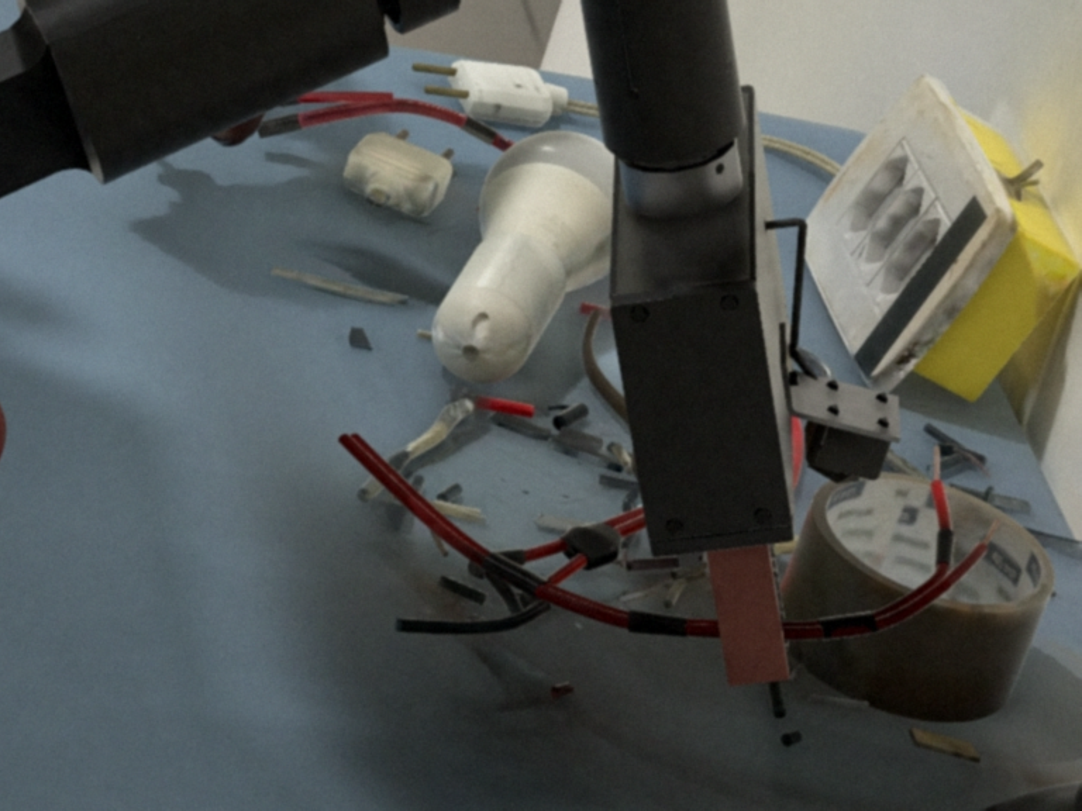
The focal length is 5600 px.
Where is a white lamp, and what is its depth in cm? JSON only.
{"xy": [507, 287], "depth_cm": 197.5}
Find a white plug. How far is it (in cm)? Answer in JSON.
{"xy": [485, 82], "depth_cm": 217.7}
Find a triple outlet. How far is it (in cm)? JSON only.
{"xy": [931, 252], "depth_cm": 206.2}
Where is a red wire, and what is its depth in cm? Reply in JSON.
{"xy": [634, 620], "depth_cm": 177.8}
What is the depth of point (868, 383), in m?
2.06
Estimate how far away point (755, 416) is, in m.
1.66
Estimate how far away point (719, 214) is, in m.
1.69
